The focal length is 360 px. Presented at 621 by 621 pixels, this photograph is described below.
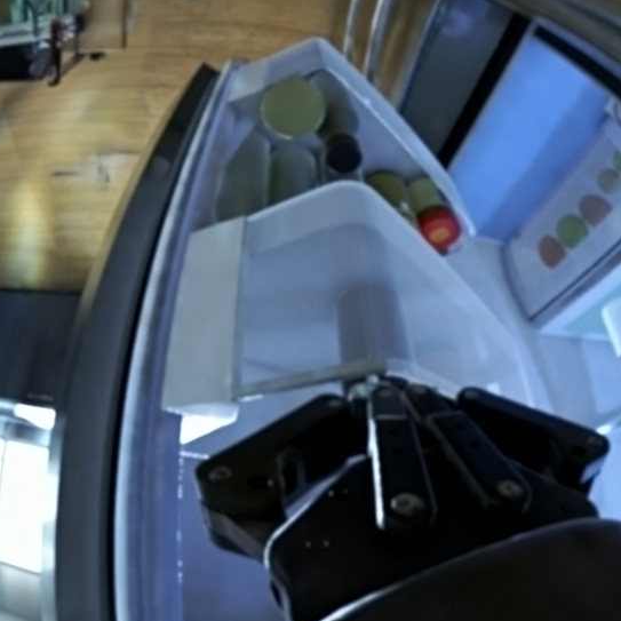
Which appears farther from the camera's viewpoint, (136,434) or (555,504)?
(136,434)

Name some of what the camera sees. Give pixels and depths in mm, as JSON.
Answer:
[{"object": "yellow lidded jar", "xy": [295, 98], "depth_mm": 254}]

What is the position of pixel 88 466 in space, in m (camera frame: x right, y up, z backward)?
(-0.166, -0.114, -0.215)

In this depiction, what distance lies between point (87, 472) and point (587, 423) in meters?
0.727

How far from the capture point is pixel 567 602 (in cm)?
2.2

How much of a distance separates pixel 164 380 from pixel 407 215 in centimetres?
35.8

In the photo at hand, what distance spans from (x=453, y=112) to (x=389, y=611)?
1.908 feet

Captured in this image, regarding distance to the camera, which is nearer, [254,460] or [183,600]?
[254,460]

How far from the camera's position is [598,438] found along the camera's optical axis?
8.1 centimetres

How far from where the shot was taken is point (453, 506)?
0.229 feet

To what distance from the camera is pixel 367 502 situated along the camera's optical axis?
73 millimetres

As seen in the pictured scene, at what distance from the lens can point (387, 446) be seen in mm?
85

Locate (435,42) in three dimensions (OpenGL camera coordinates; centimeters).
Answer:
(16.4, 35.7, -36.6)

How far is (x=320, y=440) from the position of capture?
124mm

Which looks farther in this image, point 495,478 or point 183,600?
point 183,600

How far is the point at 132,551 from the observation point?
0.107 metres

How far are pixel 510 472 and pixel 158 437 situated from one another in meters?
0.130

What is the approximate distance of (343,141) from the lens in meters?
0.263
